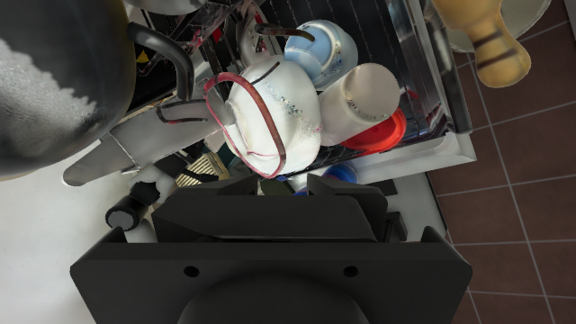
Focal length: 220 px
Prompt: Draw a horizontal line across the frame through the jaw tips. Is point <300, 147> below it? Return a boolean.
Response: False.

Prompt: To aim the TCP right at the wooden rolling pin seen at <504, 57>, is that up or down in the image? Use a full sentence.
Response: Shift up, then it points at the wooden rolling pin seen at <504, 57>.

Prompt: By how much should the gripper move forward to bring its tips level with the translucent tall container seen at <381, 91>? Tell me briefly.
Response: 6.8 cm along the approach axis.

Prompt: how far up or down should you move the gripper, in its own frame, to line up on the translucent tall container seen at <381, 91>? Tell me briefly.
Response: Move 5.7 cm up.

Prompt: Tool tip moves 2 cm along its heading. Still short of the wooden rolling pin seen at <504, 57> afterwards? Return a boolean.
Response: true

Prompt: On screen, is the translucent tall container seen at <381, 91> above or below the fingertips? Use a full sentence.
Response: The translucent tall container seen at <381, 91> appears above the fingertips in the photo.

